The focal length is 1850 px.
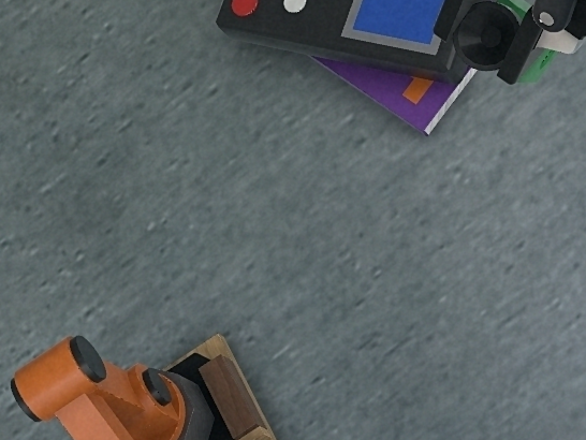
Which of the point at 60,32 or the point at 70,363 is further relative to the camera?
the point at 60,32

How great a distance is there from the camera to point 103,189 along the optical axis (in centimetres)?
82.5

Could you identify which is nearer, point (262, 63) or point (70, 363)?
point (70, 363)

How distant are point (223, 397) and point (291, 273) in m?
0.062

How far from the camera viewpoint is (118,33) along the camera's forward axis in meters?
0.848

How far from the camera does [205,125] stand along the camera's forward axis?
2.676ft

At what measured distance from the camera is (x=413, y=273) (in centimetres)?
75.7

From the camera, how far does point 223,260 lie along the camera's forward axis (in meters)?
0.792

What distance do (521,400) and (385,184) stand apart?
0.364ft

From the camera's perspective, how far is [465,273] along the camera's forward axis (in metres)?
0.748

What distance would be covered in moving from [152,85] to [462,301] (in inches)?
7.19

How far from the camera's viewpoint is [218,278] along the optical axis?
2.592 ft

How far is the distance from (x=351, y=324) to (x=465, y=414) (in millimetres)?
63

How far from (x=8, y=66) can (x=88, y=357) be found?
0.234 metres

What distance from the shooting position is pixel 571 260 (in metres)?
0.733

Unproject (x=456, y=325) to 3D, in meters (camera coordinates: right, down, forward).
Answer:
(0.066, 0.042, 0.743)

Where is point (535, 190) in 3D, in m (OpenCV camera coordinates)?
(0.098, -0.012, 0.748)

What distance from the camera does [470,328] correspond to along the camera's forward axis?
0.740 meters

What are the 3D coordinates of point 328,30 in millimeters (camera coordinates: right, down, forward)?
(15, -80, 776)

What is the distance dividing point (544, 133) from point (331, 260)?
10.3 cm
